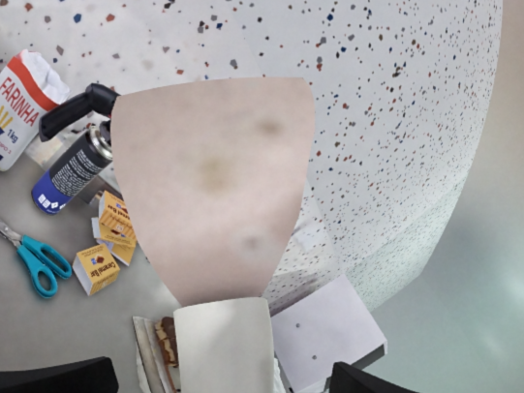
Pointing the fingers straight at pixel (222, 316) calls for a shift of 0.1 in right and 0.8 in up.
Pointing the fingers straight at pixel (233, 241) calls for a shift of 0.1 in right and 1.6 in up.
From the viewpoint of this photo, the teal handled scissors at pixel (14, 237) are 10.1 in away.
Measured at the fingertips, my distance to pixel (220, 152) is 3.9 in.
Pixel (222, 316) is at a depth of 2.9 in.
